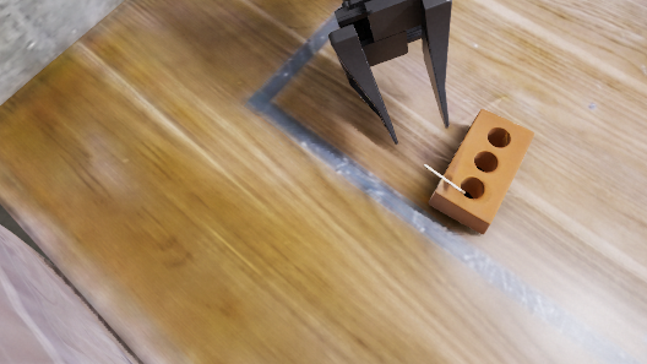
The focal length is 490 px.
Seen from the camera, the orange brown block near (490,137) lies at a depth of 47.6 cm.
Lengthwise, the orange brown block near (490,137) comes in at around 10.6 cm.
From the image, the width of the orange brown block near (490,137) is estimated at 5.5 cm.
